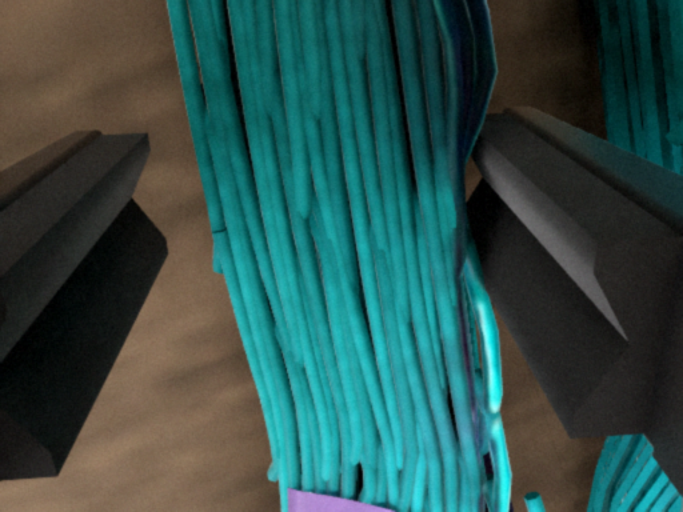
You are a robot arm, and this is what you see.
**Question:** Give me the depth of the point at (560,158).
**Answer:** Seen from the camera, the point at (560,158) lies at a depth of 77 mm.

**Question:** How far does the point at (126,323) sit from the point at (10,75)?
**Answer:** Straight-line distance, the point at (10,75) to the point at (126,323): 66 mm.

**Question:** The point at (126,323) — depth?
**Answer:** The point at (126,323) is at a depth of 84 mm.

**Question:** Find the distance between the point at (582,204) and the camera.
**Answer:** The depth of the point at (582,204) is 62 mm.

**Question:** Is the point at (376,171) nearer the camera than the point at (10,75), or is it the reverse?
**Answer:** When the point at (376,171) and the point at (10,75) are compared by distance to the camera, the closer is the point at (376,171).

